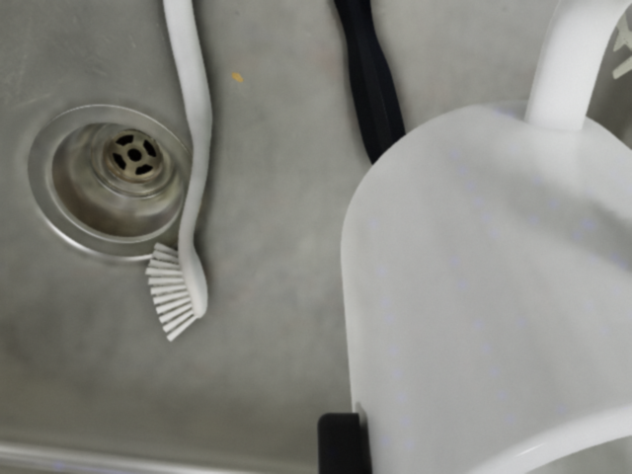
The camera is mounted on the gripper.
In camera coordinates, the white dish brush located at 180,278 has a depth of 15 inches.
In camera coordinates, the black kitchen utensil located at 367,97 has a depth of 13 inches.
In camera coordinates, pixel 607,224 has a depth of 4 inches.
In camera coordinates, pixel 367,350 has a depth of 4 inches.
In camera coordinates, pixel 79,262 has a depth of 16 inches.
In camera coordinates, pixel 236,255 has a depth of 16 inches.
